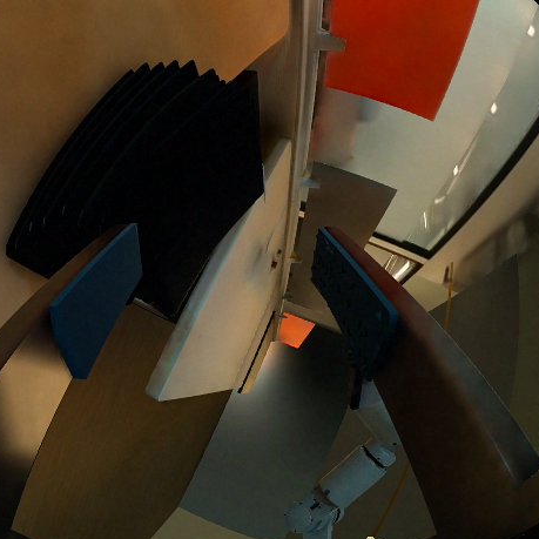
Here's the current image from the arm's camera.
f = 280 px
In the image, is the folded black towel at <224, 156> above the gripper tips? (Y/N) Y.
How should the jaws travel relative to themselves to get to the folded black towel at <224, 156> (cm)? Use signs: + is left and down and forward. (0, -3, 12)
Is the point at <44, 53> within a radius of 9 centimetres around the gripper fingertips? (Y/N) N.
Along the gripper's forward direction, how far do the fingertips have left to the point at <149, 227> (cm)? 6
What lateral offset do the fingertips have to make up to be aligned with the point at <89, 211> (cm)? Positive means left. 7
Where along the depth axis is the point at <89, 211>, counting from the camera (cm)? 13
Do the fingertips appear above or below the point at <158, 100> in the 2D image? Below.
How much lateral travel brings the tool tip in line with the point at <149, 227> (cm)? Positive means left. 5
